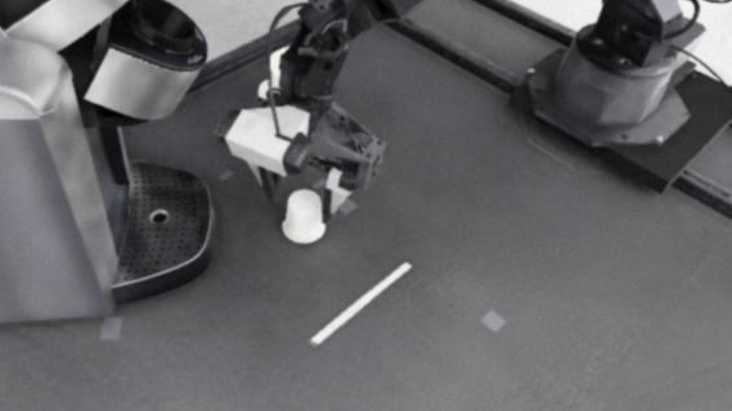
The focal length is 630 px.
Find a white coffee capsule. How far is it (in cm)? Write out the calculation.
Location: (305, 203)
Edges: (304, 190), (304, 242)
Apparent size = 242 - 190 = 52 px
Real size ≈ 6.0 cm
Depth = focal length * real size / apparent size = 630 * 6.0 / 52 = 72.7 cm
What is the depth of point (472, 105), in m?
0.910
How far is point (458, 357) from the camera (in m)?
0.637
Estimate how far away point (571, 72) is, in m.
0.822
